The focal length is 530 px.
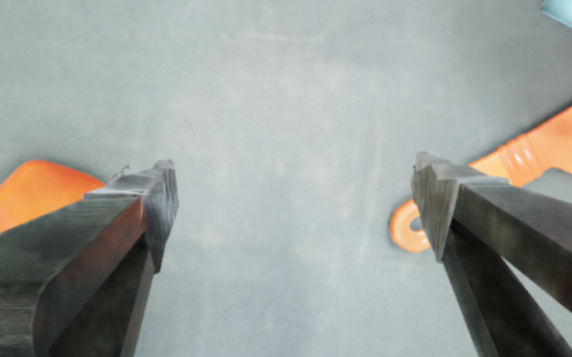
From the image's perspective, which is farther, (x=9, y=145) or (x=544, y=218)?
(x=9, y=145)

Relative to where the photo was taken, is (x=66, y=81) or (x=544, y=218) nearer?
(x=544, y=218)

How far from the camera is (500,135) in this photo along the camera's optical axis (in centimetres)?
25.5

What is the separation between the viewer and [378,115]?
0.819 feet

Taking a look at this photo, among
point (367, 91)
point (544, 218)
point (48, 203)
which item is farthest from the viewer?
point (367, 91)

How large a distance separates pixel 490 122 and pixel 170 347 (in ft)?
0.627

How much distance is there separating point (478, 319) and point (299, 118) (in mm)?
149

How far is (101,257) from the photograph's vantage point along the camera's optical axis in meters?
0.096

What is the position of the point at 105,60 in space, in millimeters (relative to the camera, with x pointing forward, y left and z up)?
(238, 80, 52)

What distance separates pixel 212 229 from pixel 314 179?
5.5 cm

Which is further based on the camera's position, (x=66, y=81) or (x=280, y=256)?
(x=280, y=256)

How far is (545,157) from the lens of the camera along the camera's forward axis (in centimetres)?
25.3

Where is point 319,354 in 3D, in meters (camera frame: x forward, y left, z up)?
(0.272, -0.017, -0.090)

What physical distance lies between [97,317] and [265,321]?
0.528ft

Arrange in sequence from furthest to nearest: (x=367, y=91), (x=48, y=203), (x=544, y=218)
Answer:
(x=367, y=91)
(x=48, y=203)
(x=544, y=218)

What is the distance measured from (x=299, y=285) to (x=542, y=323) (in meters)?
0.160

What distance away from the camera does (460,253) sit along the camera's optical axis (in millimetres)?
125

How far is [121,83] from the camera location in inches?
9.47

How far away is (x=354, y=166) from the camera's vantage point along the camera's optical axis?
0.254 metres

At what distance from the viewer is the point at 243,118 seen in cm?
24.7

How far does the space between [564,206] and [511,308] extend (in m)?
0.026

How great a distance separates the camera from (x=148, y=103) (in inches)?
9.57

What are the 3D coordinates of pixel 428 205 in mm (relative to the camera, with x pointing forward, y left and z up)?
(136, -36, -7)
